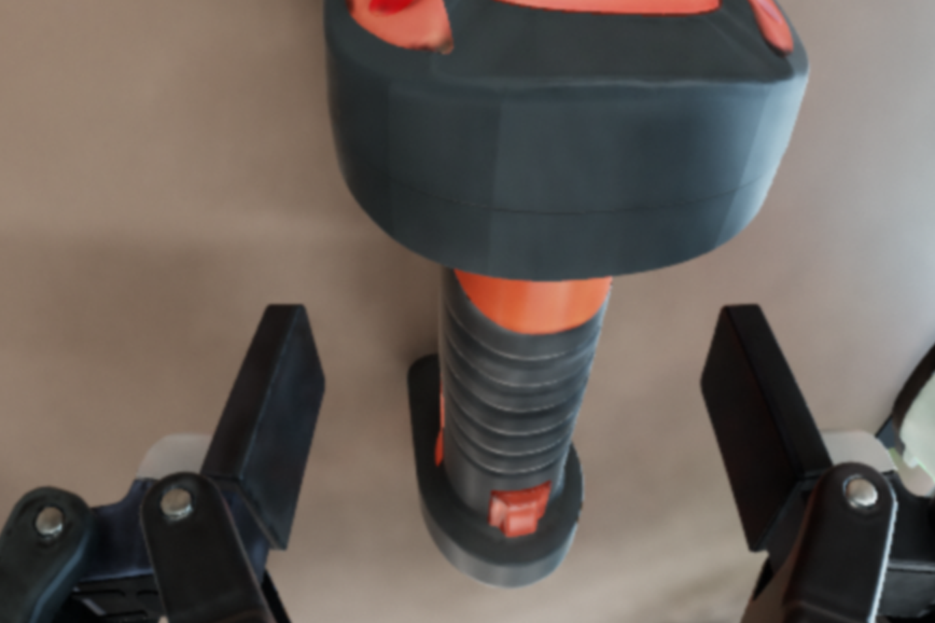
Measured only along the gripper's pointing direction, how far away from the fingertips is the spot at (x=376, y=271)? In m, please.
0.061 m

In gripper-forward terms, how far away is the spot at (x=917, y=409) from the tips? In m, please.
0.120 m

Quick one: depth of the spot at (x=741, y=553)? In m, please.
0.423 m

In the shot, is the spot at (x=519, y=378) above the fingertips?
No

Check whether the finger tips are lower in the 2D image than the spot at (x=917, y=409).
No

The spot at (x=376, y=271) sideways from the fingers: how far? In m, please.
Left 0.041 m

